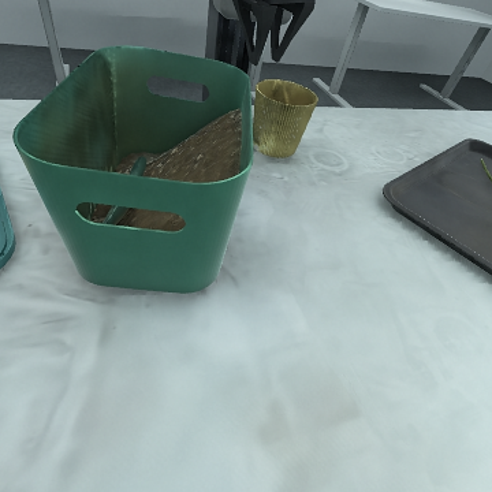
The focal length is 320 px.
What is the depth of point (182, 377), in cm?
26.5
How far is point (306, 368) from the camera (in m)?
0.288
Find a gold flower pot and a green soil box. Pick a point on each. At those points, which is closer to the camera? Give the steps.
Gold flower pot: pixel (278, 115), depth ≈ 47.1 cm
Green soil box: pixel (108, 123), depth ≈ 38.5 cm
Comparison: 38.5 < 47.1
Closer: green soil box
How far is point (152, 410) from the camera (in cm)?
24.4
